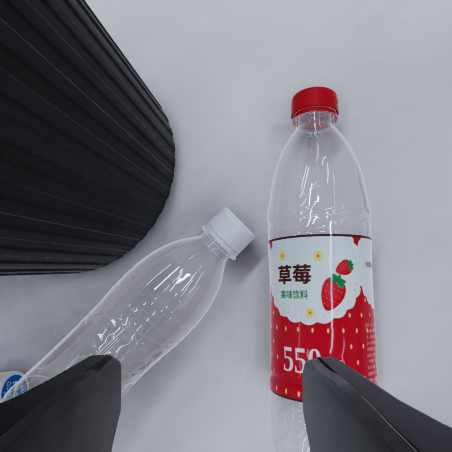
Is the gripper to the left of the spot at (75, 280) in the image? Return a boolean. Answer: false
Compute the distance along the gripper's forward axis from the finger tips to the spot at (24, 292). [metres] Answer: 0.257
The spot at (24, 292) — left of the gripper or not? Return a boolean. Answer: true
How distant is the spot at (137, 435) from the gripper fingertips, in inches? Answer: 9.7
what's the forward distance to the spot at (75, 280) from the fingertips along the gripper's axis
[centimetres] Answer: 24.5
